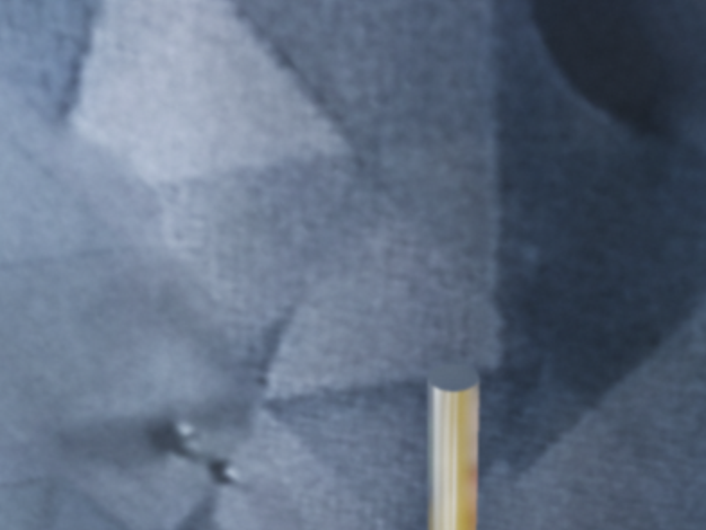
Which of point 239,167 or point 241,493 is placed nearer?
point 239,167

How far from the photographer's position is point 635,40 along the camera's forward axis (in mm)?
85

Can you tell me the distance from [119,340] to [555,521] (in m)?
0.053

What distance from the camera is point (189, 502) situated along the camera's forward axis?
0.388 feet

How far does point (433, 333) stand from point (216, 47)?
0.036 m

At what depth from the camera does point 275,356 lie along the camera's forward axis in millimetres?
107

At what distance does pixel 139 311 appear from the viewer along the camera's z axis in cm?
10.6

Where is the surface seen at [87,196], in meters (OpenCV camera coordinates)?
(-0.026, -0.007, 0.100)

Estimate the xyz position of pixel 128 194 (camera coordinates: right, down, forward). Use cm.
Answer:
(-2.2, -0.7, 9.9)

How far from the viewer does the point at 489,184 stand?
0.094 meters

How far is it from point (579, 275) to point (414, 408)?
2.4 centimetres

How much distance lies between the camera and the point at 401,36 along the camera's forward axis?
88 millimetres

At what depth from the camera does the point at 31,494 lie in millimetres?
120

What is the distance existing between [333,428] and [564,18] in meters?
0.051

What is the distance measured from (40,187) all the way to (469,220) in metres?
0.042

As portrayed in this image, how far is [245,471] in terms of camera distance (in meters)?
0.115

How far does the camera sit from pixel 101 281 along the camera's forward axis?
0.104 m

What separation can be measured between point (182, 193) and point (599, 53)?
4.2 cm

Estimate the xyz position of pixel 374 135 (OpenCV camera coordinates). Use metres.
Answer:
(0.002, -0.012, 0.093)
